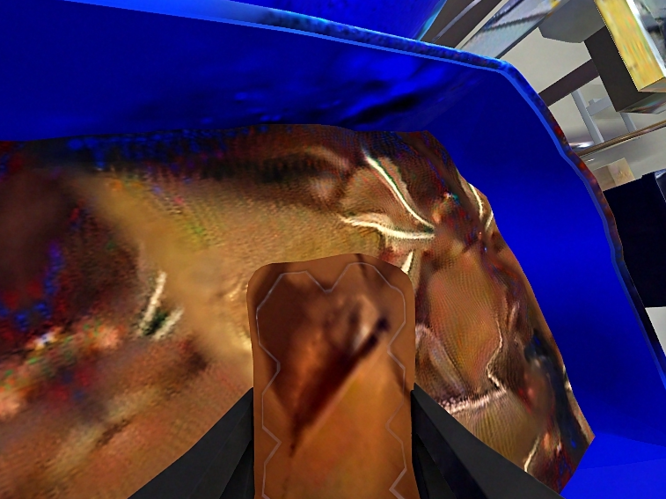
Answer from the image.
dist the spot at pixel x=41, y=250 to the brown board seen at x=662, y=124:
125.9 cm
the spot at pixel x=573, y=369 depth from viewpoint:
44.7 cm
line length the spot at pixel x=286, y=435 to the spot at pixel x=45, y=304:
20.9 cm
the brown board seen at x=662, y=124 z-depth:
80.8 cm
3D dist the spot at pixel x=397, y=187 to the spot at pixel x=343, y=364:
31.6 cm
